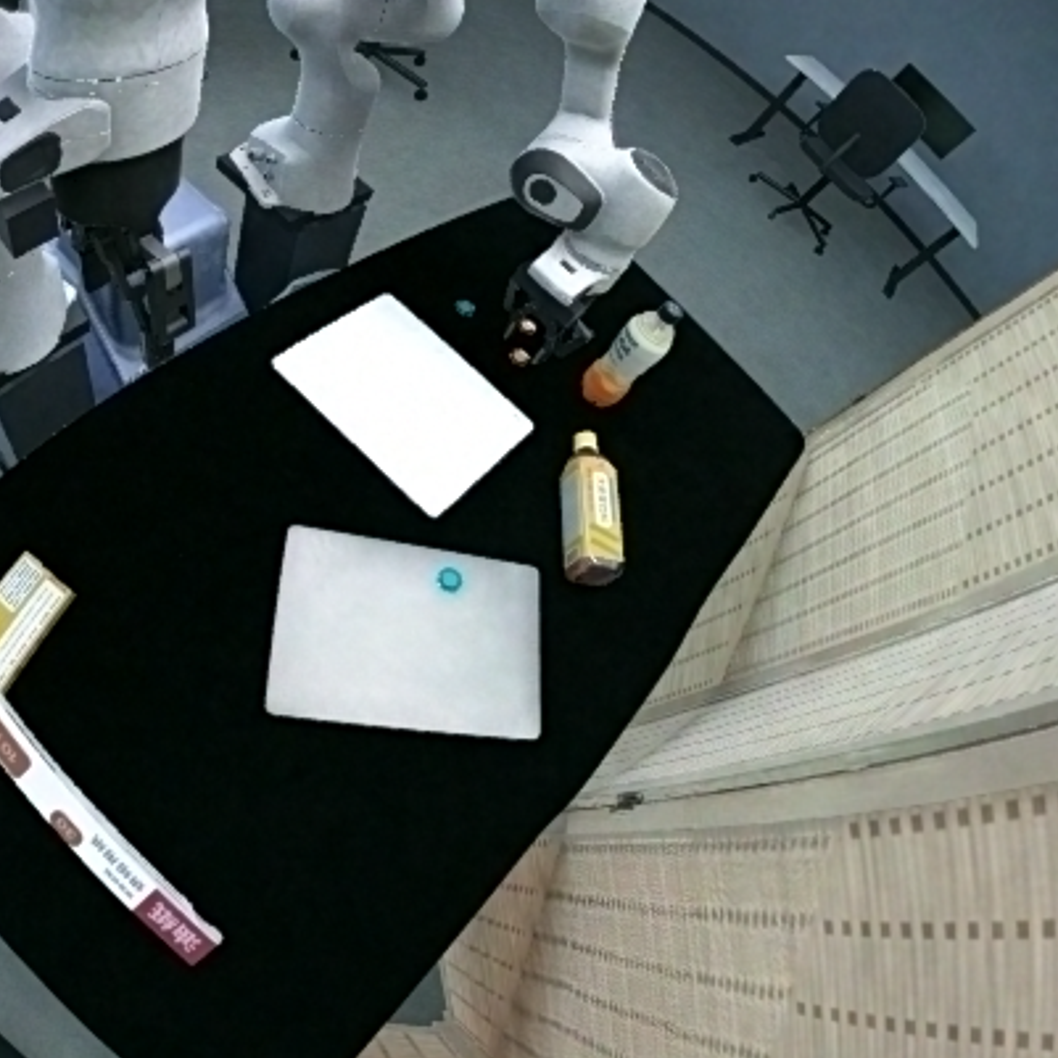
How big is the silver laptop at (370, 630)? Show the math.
True size ≈ 29.8 cm
Opposite edges: (275, 619), (538, 652)
Size in the image = sqrt((538 - 275)^2 + (652 - 619)^2) = 265 px
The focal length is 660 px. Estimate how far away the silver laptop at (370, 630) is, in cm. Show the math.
Distance from the camera = focal length * true size / size in the image = 660 * 29.8 / 265 = 74.2 cm
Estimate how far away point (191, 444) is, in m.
0.676
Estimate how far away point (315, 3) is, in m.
0.503
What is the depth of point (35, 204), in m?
0.194
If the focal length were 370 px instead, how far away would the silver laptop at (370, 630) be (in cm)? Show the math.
Distance from the camera = focal length * true size / size in the image = 370 * 29.8 / 265 = 41.6 cm
